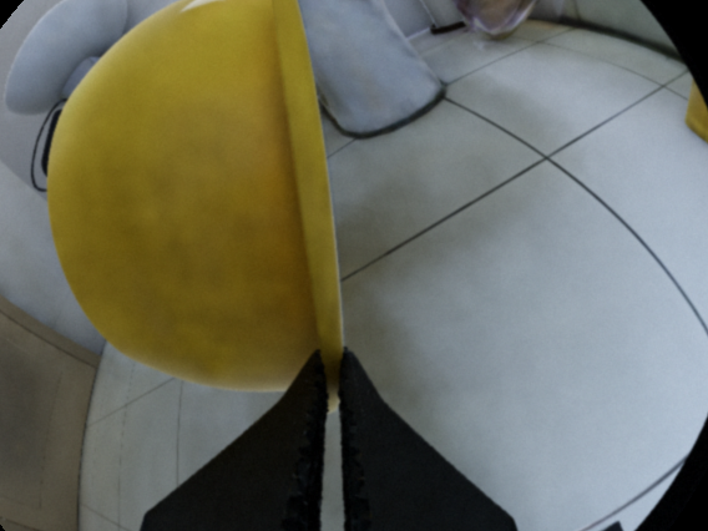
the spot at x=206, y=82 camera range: 6.1 cm
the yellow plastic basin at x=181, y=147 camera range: 6.3 cm
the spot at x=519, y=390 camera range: 16.5 cm
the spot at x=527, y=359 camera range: 17.4 cm
